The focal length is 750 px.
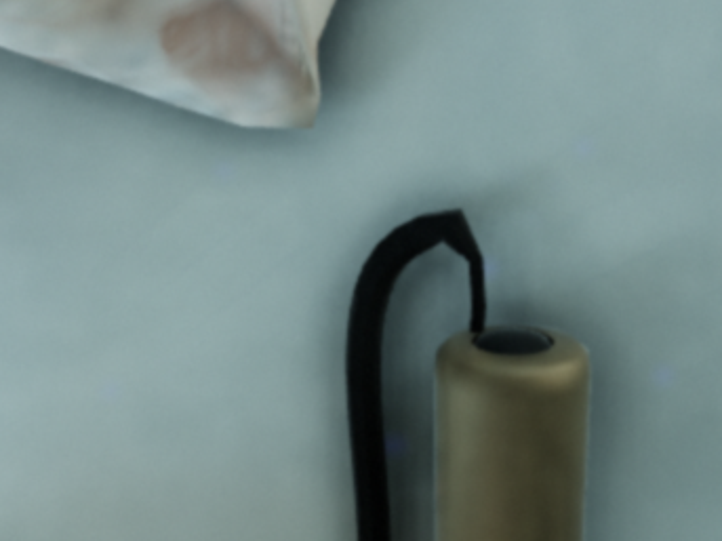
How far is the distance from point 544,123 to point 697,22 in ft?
0.095

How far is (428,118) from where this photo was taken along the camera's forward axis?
0.124 meters

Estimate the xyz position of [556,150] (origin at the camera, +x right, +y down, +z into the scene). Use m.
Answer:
(0.033, -0.020, 0.121)

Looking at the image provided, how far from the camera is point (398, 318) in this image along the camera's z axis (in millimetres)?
132

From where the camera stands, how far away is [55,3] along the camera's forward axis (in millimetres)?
111

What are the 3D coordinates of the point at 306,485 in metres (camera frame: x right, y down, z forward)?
(-0.009, 0.040, 0.143)

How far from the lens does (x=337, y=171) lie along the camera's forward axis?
128 millimetres

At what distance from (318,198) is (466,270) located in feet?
0.090

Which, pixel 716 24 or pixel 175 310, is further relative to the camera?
pixel 175 310

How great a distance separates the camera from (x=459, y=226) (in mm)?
116

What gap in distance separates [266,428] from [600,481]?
62mm

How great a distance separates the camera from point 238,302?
137mm

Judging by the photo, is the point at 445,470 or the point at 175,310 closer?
the point at 445,470

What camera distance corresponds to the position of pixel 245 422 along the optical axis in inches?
5.59

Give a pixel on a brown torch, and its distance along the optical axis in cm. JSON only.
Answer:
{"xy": [487, 403], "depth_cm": 10.6}

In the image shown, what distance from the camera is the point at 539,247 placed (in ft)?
0.410

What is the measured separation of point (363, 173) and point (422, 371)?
3.6cm
